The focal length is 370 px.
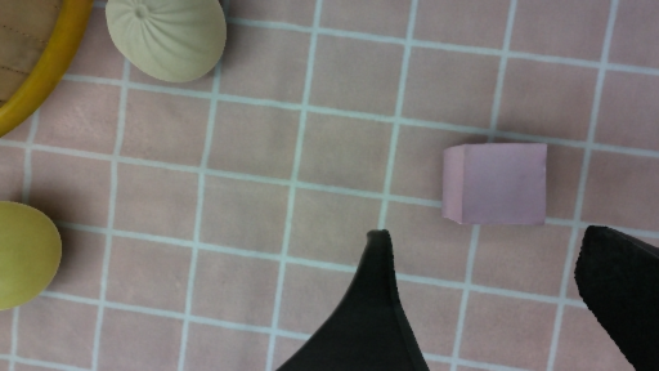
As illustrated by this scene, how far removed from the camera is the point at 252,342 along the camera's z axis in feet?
0.643

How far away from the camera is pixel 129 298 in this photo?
0.199 meters

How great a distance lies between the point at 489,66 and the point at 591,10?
54 mm

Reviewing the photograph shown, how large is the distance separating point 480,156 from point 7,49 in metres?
0.211

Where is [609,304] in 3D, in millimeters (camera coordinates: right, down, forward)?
(79, 34, 105)

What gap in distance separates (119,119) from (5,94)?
0.050m

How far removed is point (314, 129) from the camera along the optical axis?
0.622 ft

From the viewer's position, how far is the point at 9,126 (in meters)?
0.195

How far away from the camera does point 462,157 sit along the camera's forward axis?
0.153 metres

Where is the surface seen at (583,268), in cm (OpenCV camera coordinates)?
(7.8, 2.6, 11.4)

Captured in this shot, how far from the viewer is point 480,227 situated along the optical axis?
0.187 metres

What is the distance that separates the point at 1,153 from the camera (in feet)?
0.652

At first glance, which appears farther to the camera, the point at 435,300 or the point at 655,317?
the point at 435,300

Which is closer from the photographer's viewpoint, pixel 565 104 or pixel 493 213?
pixel 493 213

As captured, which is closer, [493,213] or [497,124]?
[493,213]

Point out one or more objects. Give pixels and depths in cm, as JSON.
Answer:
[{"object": "pink cube", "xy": [515, 196], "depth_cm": 15.1}]

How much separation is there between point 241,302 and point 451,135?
13.8 cm

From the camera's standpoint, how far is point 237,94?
191 millimetres
